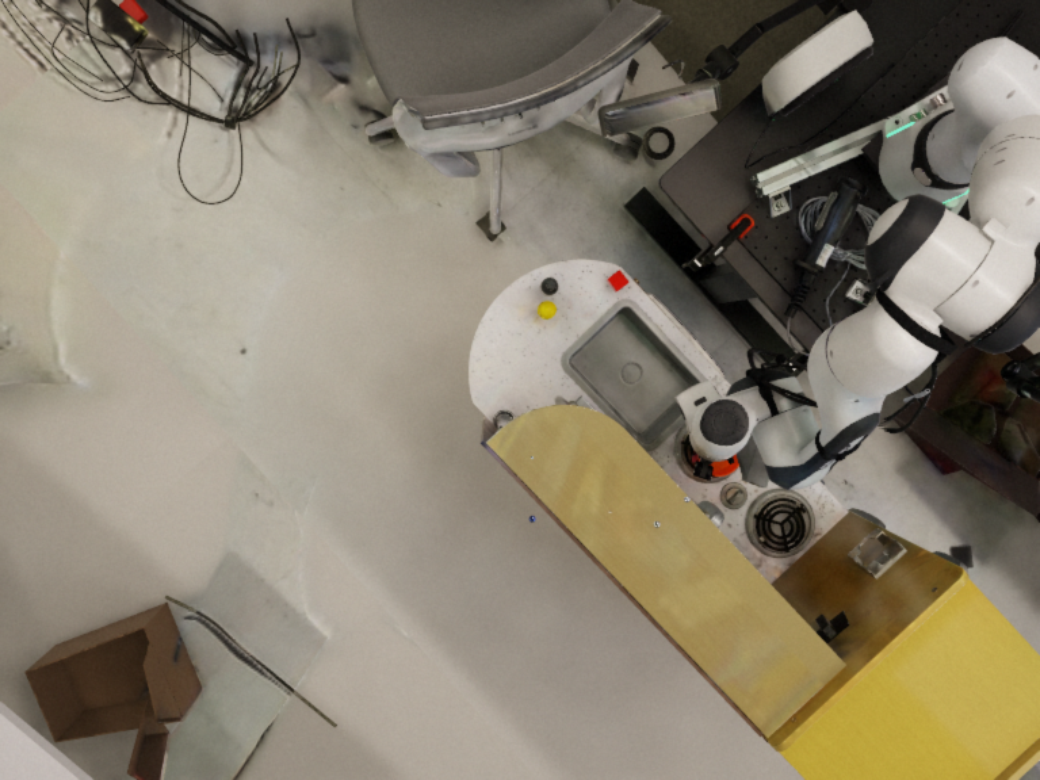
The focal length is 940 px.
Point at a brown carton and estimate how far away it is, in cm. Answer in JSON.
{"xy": [98, 681], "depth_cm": 237.7}
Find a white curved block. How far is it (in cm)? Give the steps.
Pixel: (847, 52)
Edges: (799, 44), (828, 86)
Size in the image = √((828 − 799)² + (86 − 44)²) = 51 px
Real size ≈ 7.9 cm
Distance from the camera = focal length × real size / size in the image = 940 × 7.9 / 51 = 145.6 cm
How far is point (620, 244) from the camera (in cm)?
235.1
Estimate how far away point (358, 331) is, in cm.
234.6
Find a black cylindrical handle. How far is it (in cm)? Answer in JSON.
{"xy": [841, 207], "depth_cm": 159.8}
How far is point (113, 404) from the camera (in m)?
2.340
